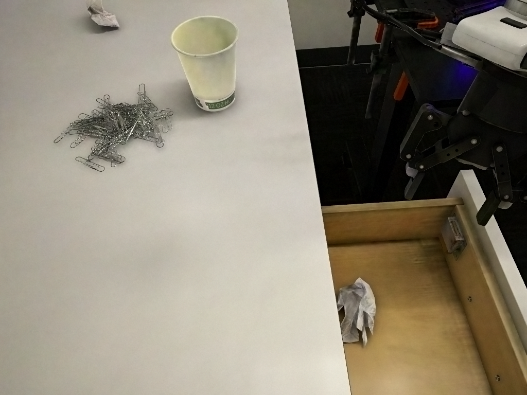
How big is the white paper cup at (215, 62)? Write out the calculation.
Real size ~ 12.4 cm
Edge pixels: (196, 16), (233, 102)
Apparent size = sqrt((233 - 196)**2 + (102 - 16)**2) = 94 px
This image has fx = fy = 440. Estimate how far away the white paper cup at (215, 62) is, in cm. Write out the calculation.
Distance = focal length * real size / apparent size = 440 * 12.4 / 94 = 58.0 cm
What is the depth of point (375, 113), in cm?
182.6
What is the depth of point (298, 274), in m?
0.473
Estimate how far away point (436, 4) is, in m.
0.848
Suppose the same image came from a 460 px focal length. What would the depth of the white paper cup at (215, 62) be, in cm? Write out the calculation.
Distance = focal length * real size / apparent size = 460 * 12.4 / 94 = 60.7 cm
